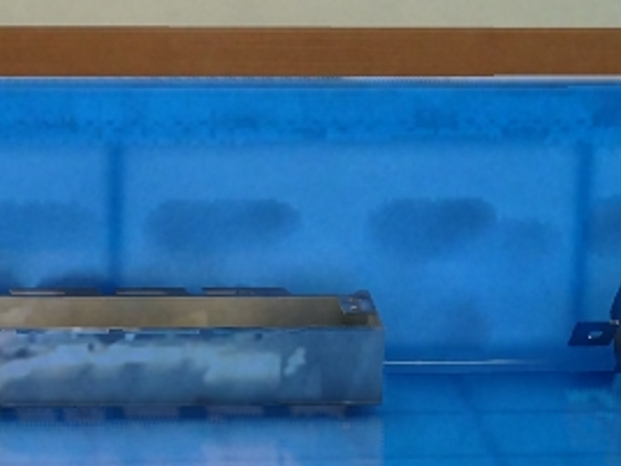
As the crow flies, the silver metal bracket located at (x=344, y=362) to the point at (x=446, y=244) is 5.0 centimeters.
Going straight from the point at (x=522, y=277) to the point at (x=184, y=114) covers 9.6 centimeters.
Relative to the camera, the silver metal bracket located at (x=344, y=362) sits at a depth of 94.0 centimeters.
Between the point at (x=54, y=274) and the point at (x=107, y=388), the distance is 4.1 centimeters.
The point at (x=269, y=418) is at a depth of 93.9 centimeters.
From where the picture was taken, the point at (x=107, y=388) is about 93.5 centimeters away.
The depth of the point at (x=446, y=244) is 97.2 centimeters.
